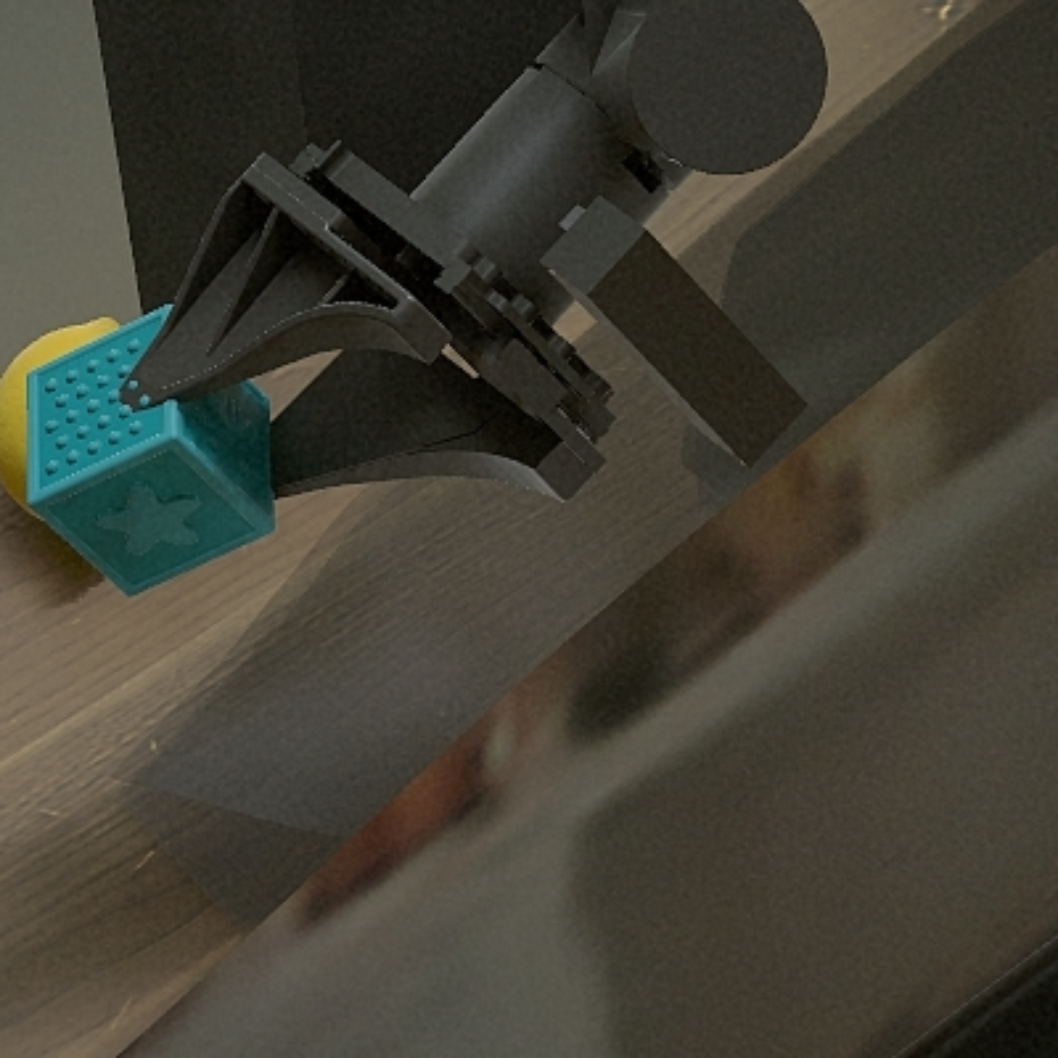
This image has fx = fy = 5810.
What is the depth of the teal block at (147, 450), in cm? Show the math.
Real size ≈ 7.5 cm
Endpoints: (95, 339), (201, 565)
Apparent size = √((201 - 95)² + (565 - 339)²) = 250 px
Distance from the camera = focal length × real size / apparent size = 5810 × 7.5 / 250 = 174.3 cm
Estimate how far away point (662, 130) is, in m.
1.62
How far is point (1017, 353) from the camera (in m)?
0.79
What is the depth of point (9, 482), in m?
1.91
